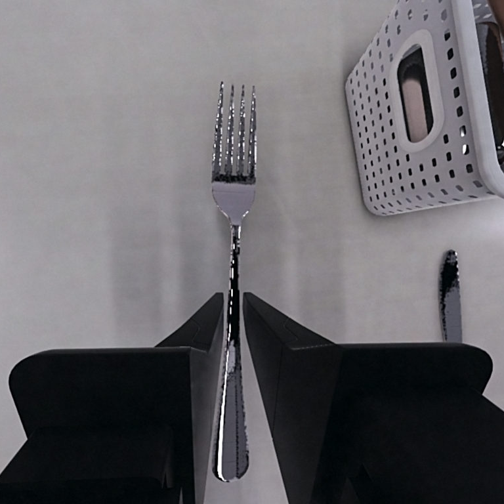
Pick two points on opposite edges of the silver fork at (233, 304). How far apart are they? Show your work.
True size ≈ 20.5 cm
Opposite edges: (233, 83), (233, 481)
Size in pixels = 481 − 83 = 398 px
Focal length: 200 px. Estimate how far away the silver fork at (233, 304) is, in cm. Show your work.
Distance from the camera = focal length × true size ÷ size in pixels = 200 × 20.5 ÷ 398 = 10.3 cm
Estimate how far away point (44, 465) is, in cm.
2.9
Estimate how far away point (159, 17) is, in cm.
17.1
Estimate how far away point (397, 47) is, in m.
0.125
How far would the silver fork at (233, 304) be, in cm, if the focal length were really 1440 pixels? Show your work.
Distance from the camera = focal length × true size ÷ size in pixels = 1440 × 20.5 ÷ 398 = 74.2 cm
